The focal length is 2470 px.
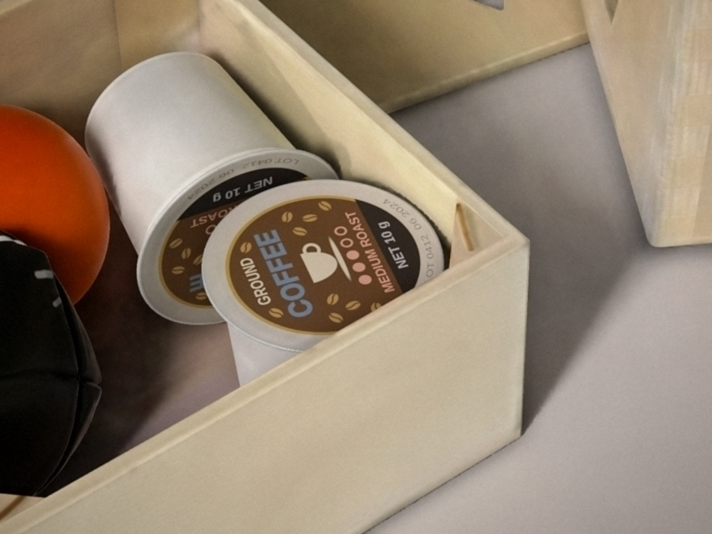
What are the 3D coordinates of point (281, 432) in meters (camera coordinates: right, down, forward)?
(-0.015, 0.032, 0.484)

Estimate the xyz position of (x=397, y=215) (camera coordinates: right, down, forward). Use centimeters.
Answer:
(0.9, -1.1, 52.3)

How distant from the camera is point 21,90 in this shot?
0.569m

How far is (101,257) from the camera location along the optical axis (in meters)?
0.547

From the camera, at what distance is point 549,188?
0.598m

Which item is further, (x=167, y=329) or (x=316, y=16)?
(x=316, y=16)

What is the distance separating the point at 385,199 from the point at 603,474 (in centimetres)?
7.7

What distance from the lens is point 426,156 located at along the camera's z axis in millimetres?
517

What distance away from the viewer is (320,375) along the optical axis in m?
0.481

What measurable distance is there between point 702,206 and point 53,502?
18.7 centimetres

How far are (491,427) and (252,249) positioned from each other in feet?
0.216

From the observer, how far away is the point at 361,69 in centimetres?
62.2

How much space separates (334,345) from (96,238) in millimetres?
83

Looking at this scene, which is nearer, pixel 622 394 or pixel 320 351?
pixel 320 351

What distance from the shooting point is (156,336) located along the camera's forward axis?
22.08 inches

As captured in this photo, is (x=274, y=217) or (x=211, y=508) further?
(x=274, y=217)

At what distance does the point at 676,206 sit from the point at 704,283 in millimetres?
20

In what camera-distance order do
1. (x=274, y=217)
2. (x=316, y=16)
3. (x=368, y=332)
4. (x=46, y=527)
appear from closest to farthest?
(x=46, y=527) → (x=368, y=332) → (x=274, y=217) → (x=316, y=16)

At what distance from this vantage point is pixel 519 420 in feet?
1.767

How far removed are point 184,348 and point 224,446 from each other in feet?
0.285

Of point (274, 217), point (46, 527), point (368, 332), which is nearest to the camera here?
point (46, 527)

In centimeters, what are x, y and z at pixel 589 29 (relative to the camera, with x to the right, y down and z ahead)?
(5.9, -6.0, 62.8)

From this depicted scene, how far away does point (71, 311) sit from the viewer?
0.514m
